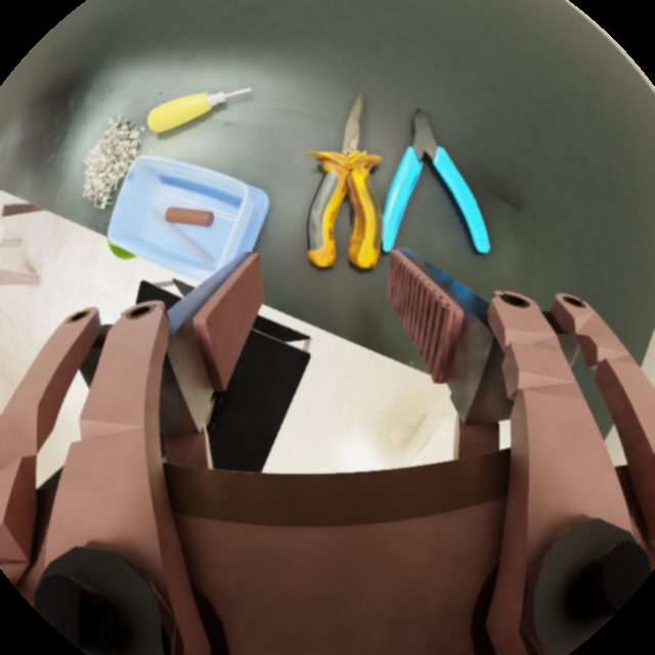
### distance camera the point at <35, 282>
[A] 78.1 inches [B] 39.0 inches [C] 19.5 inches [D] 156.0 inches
[B]

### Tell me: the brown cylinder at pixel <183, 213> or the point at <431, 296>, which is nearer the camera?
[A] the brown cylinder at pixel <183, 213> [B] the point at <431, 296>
[B]

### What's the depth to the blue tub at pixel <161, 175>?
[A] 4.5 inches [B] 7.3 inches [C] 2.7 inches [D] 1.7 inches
[B]

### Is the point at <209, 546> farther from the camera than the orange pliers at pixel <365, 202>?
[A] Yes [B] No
[B]

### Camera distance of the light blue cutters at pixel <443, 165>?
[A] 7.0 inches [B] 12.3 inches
[A]

